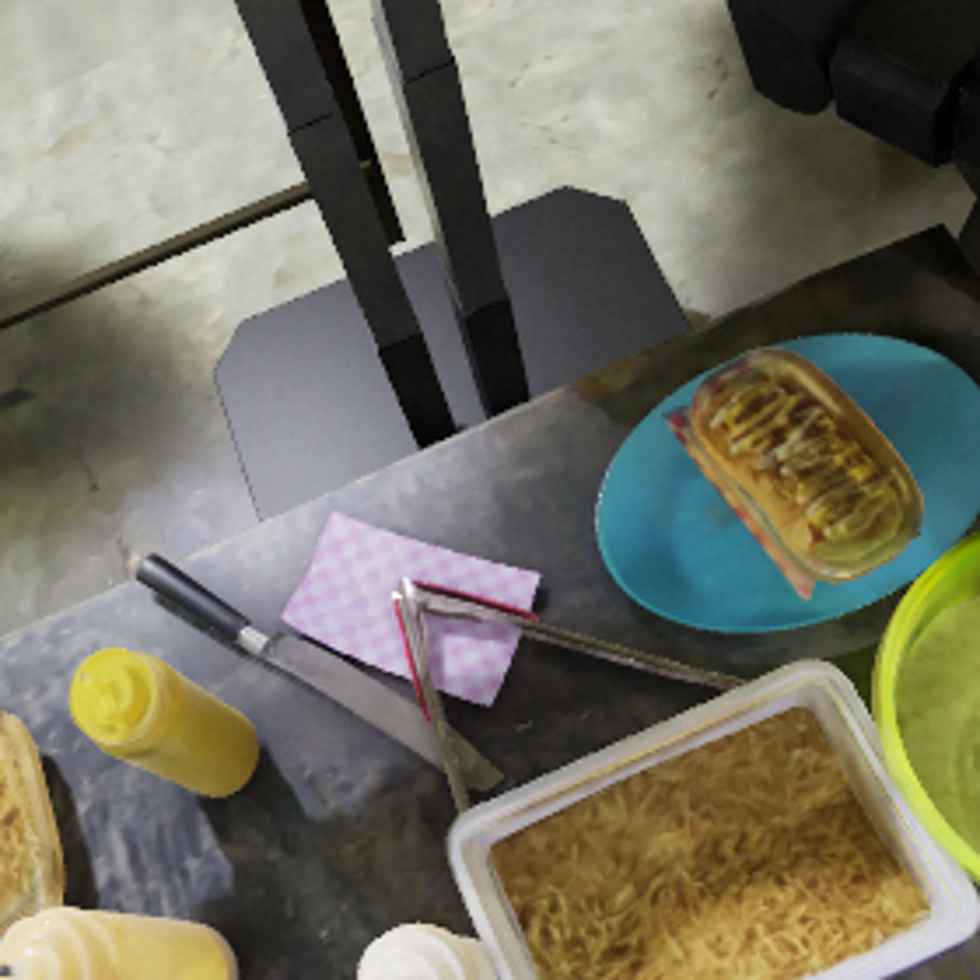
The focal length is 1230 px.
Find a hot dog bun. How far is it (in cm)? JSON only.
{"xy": [799, 456], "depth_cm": 82.0}
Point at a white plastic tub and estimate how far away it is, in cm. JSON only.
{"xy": [498, 929], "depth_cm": 74.0}
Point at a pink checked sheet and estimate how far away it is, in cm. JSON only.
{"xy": [362, 558], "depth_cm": 92.5}
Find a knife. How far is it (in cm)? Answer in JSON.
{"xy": [183, 586], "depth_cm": 93.5}
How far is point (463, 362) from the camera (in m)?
1.624
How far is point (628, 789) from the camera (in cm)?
77.3
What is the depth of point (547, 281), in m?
1.635
